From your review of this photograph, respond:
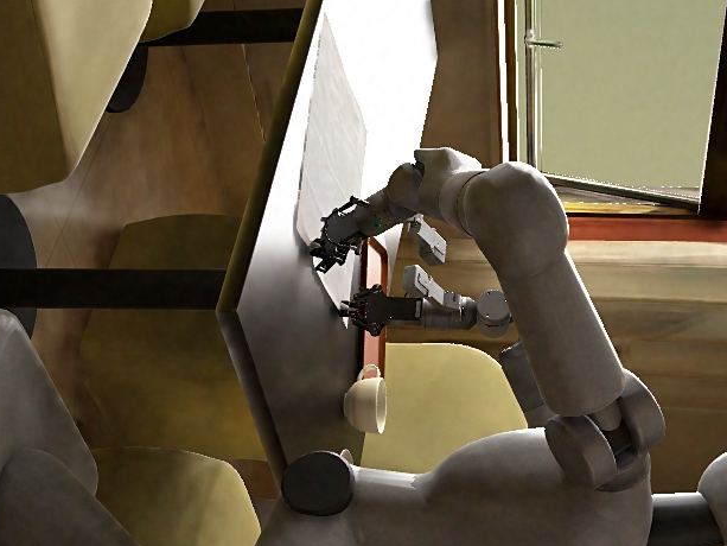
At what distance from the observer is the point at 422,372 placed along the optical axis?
3.036 m

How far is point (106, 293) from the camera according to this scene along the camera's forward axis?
7.026 feet

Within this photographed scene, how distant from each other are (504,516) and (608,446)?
197 mm

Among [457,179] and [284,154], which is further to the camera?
[284,154]

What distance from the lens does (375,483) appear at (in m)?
1.649

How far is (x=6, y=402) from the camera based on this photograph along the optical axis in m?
1.729

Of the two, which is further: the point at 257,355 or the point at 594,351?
the point at 257,355

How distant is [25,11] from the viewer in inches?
58.44

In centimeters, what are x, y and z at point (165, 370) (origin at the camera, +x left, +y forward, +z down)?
(43.6, 259.9, 21.6)

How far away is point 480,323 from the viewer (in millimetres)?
2051

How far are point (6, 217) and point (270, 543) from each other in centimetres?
100.1

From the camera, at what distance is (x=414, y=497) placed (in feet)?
5.341

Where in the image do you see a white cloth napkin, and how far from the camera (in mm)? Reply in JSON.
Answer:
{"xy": [332, 105], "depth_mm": 2061}

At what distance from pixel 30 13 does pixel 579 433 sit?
0.852 m

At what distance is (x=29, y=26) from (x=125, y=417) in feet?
4.787

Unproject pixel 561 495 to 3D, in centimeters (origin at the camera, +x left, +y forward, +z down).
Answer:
(-24.7, 150.4, 27.9)

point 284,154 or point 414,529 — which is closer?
point 414,529

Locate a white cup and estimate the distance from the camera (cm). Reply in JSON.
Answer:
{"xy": [367, 407], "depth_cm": 212.4}

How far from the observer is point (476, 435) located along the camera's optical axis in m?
2.932
